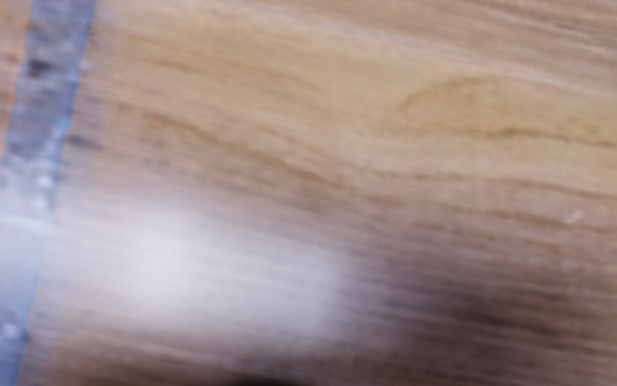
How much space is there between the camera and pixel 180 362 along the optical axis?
0.197 metres

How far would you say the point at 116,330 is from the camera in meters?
0.196

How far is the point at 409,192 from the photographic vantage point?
202mm

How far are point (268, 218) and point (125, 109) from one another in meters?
0.056

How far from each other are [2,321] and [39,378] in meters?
0.022

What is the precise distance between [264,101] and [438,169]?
59mm

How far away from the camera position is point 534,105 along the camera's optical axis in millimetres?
204

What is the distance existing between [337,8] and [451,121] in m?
0.050

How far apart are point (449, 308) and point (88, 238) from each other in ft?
0.384

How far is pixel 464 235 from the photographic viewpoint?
202mm

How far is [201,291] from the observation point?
19.8cm

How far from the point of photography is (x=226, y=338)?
0.650ft

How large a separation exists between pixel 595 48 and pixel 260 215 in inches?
4.59

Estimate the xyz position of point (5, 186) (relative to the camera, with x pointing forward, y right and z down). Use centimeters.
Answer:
(19.6, -9.6, -0.2)

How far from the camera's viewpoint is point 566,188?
0.204m

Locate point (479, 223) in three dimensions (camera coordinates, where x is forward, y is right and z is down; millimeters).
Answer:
(203, 54, 10)

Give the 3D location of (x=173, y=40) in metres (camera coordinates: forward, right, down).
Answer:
(0.200, -0.042, -0.047)

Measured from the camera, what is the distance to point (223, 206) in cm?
19.9
